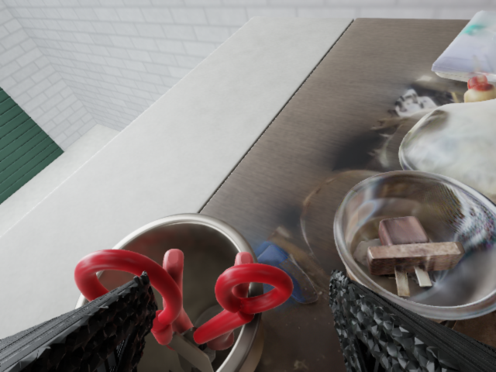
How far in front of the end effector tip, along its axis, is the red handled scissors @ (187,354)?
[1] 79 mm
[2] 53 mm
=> 1
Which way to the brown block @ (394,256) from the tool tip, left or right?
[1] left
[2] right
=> 2
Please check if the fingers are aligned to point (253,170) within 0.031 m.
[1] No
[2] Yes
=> 1
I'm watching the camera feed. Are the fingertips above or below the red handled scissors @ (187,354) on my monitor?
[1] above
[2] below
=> 1
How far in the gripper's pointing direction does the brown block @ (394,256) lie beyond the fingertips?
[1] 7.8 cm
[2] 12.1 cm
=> 2
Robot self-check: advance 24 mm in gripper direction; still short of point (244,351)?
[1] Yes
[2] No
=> 1
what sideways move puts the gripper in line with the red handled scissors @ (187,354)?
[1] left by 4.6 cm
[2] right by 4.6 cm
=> 1
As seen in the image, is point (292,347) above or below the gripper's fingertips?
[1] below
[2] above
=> 1
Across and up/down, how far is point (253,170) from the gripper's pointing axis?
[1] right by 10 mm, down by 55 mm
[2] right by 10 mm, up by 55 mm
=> 1
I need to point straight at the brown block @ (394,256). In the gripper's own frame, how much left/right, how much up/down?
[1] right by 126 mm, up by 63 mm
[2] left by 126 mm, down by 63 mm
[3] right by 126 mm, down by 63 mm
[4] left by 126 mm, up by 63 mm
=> 3
